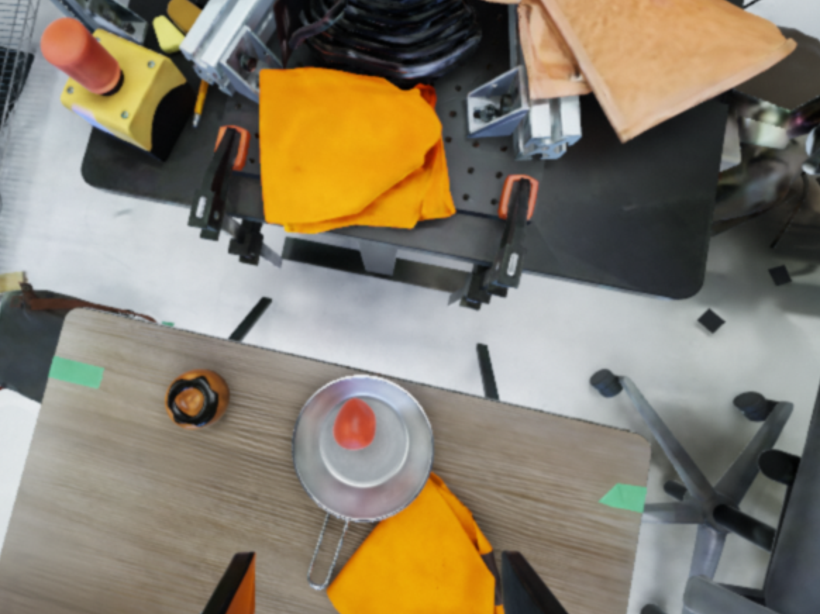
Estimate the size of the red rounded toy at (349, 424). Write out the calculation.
Real size ≈ 4.0 cm
Opposite edges: (333, 424), (375, 424)
Size in pixels = 375 - 333 = 42 px
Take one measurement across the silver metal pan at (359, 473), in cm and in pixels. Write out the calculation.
Real size ≈ 12.3 cm
Opposite edges: (303, 486), (431, 470)
Size in pixels = sqrt((431 - 303)^2 + (486 - 470)^2) = 129 px
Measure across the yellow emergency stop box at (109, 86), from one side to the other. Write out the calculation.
Real size ≈ 8.3 cm
Opposite edges: (91, 125), (132, 42)
Size in pixels = sqrt((132 - 91)^2 + (125 - 42)^2) = 93 px
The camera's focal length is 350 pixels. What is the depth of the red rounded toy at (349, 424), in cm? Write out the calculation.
Depth = focal length * real size / size in pixels = 350 * 4.0 / 42 = 33.3 cm
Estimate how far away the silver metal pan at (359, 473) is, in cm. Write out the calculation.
Depth = focal length * real size / size in pixels = 350 * 12.3 / 129 = 33.4 cm
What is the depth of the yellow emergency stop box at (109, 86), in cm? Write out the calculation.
Depth = focal length * real size / size in pixels = 350 * 8.3 / 93 = 31.2 cm
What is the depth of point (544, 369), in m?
1.013
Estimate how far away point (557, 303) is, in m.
1.025
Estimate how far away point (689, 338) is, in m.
0.997
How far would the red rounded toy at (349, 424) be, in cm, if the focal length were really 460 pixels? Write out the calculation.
Depth = focal length * real size / size in pixels = 460 * 4.0 / 42 = 43.8 cm
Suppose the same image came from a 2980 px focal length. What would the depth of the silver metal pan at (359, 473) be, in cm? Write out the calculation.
Depth = focal length * real size / size in pixels = 2980 * 12.3 / 129 = 284.1 cm
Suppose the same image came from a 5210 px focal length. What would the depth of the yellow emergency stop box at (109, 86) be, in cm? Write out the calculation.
Depth = focal length * real size / size in pixels = 5210 * 8.3 / 93 = 465.0 cm
